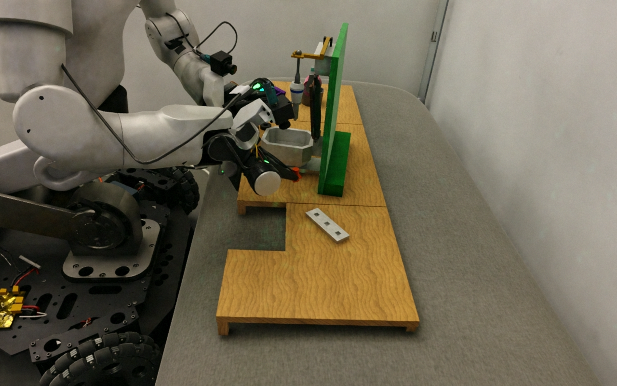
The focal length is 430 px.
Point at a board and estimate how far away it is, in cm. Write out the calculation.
Pixel: (296, 285)
Edge pixels: (224, 269), (403, 266)
Apparent span = √((403 - 224)² + (269 - 266)²) = 179 px
Actual span ≈ 24.6 cm
Depth = focal length × actual span / apparent span = 430 × 24.6 / 179 = 59.1 cm
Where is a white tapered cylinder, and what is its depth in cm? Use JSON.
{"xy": [295, 96], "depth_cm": 64.1}
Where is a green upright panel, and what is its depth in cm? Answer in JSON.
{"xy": [331, 183], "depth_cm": 71.2}
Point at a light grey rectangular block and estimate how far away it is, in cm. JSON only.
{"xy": [341, 235], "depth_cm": 63.1}
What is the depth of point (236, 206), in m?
0.74
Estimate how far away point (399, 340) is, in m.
0.53
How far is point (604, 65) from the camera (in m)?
0.70
